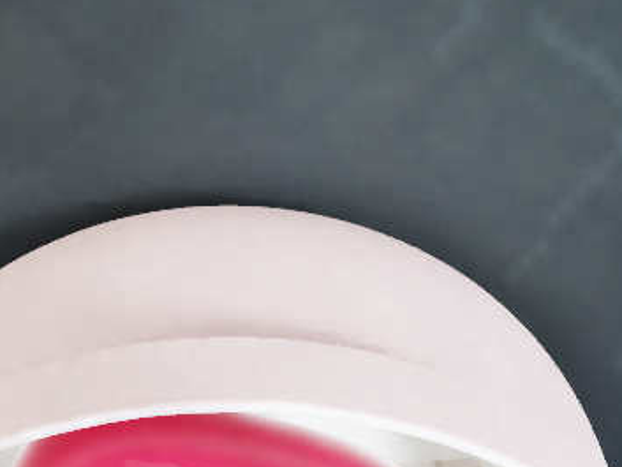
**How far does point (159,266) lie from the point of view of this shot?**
16.4 cm

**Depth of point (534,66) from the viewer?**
18.2 cm

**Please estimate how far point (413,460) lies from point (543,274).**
3.3 cm

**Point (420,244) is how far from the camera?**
19.3 cm

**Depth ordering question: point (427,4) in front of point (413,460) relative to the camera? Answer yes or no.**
Yes

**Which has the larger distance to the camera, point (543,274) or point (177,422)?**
Point (543,274)

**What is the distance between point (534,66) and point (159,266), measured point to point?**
5.4 cm

